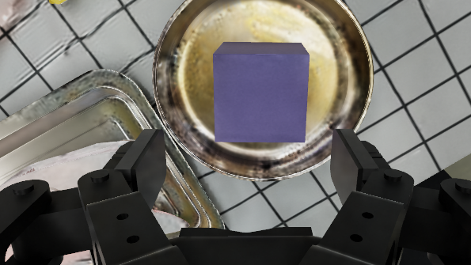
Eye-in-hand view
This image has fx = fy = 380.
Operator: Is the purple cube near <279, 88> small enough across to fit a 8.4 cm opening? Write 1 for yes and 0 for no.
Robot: 1
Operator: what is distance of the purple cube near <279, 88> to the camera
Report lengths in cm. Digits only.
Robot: 20.7
